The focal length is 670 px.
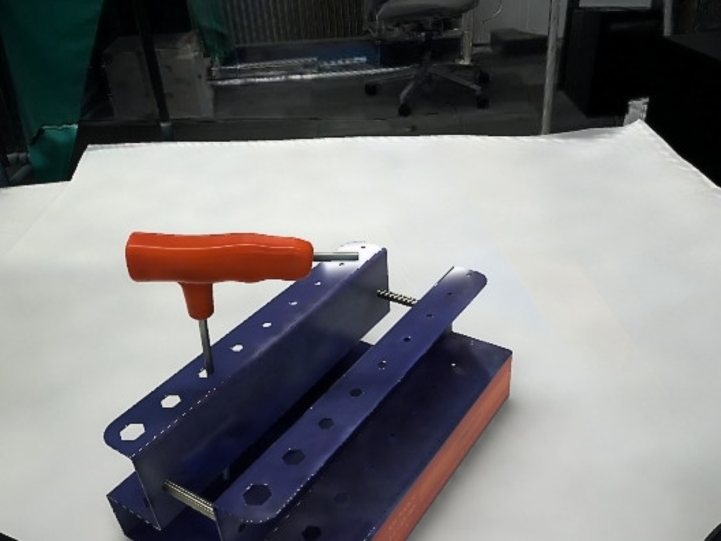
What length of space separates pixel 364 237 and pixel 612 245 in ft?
0.66

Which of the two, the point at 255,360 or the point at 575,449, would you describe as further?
the point at 575,449

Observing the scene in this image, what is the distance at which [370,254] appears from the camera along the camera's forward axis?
0.39m

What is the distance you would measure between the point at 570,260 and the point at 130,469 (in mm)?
347

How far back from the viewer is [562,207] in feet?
1.94

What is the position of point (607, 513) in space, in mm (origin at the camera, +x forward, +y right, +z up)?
(321, 121, -119)

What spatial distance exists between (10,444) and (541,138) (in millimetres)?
577

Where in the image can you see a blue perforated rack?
(349, 489)

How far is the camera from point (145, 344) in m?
0.47

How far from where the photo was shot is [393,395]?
0.35 meters

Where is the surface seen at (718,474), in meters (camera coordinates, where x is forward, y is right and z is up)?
(0.336, 0.184, -0.105)

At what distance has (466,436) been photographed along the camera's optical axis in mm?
350

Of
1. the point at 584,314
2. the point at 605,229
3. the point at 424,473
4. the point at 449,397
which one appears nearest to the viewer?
the point at 424,473

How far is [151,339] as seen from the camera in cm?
46.9

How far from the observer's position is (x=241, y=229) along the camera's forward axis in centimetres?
59.8

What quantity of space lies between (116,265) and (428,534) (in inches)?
14.24

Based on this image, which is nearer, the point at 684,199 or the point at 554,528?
the point at 554,528

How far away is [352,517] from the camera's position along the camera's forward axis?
290 mm
